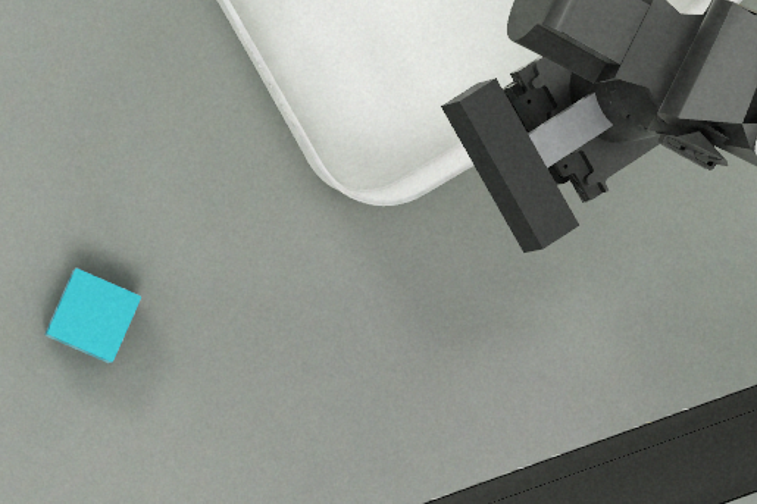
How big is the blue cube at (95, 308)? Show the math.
Physical span ≈ 4.0 cm
Edge pixels: (78, 349), (108, 282)
Span in the image = √((108 − 78)² + (349 − 282)²) = 73 px
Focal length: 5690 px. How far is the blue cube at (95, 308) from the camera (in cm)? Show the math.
Depth = focal length × physical span ÷ span in the image = 5690 × 4.0 ÷ 73 = 311.8 cm
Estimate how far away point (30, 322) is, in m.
3.162
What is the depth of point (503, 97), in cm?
299.2
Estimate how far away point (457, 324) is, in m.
3.192
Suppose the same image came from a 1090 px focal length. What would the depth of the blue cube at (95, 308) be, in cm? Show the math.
Depth = focal length × physical span ÷ span in the image = 1090 × 4.0 ÷ 73 = 59.7 cm
